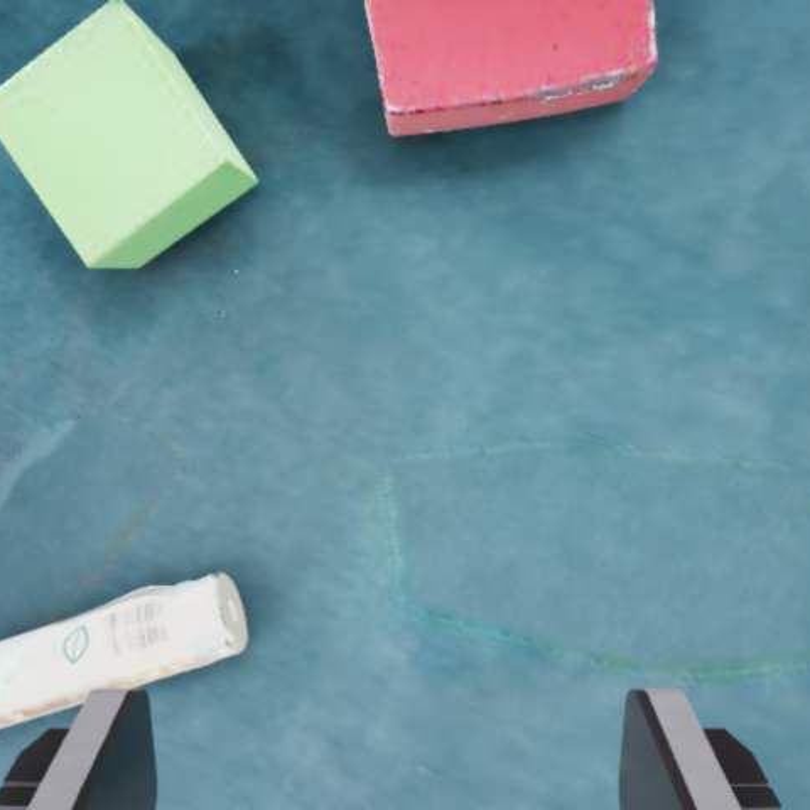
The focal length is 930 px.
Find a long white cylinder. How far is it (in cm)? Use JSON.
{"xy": [112, 650], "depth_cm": 40.5}
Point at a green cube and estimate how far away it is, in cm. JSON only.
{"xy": [81, 137], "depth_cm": 35.1}
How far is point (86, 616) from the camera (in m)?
0.417
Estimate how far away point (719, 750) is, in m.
0.120
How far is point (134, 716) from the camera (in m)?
0.123
